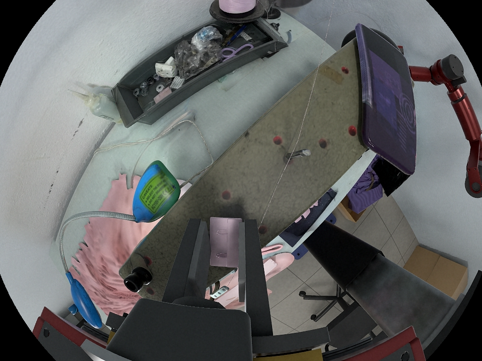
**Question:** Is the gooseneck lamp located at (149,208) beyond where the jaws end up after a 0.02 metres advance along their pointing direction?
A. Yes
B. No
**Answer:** A.

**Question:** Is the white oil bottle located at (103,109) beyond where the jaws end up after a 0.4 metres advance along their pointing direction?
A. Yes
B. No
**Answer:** B.

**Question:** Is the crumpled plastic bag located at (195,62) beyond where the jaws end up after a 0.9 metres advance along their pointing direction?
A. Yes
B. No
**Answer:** B.

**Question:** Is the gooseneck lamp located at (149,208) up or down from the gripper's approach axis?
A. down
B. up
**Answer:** A.

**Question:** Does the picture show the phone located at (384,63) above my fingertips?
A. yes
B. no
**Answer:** A.

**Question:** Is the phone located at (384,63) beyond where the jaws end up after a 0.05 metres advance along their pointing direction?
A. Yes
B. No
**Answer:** A.

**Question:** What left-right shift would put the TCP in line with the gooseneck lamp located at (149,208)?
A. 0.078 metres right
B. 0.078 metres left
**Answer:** B.

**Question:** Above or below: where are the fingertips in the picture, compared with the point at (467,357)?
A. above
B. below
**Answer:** A.

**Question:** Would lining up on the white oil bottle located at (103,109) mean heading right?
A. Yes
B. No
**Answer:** B.

